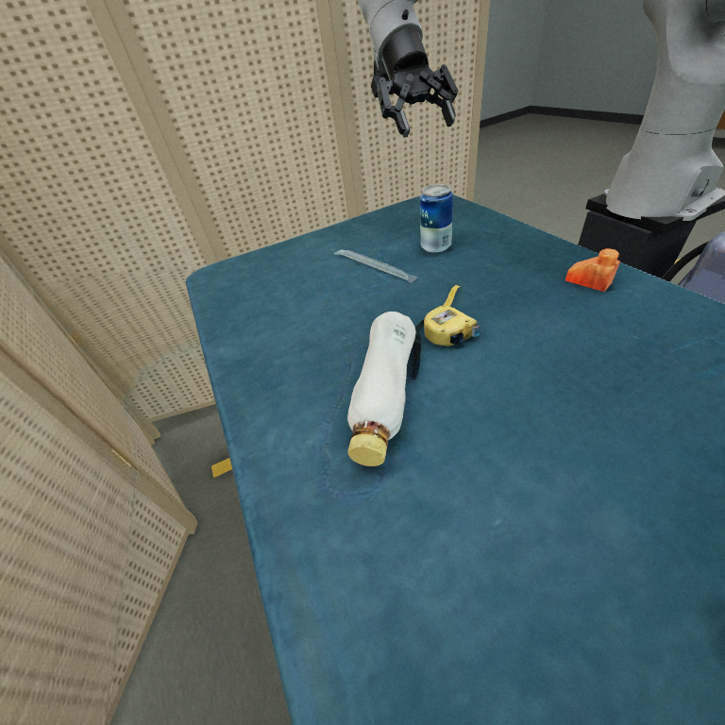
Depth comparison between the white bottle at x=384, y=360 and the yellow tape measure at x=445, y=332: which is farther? The yellow tape measure is more distant.
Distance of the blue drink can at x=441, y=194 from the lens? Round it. Around 65 centimeters.
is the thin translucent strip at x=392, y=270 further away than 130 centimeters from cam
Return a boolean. False
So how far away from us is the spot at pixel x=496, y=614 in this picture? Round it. Somewhere near 29 centimeters.
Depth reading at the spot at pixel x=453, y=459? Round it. 39 centimeters or so.
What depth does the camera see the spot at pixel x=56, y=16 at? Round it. About 72 centimeters from the camera.
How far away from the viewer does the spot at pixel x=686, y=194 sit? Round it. Somewhere near 65 centimeters.
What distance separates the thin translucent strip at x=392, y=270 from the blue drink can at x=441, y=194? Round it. About 16 centimeters, straight-line.
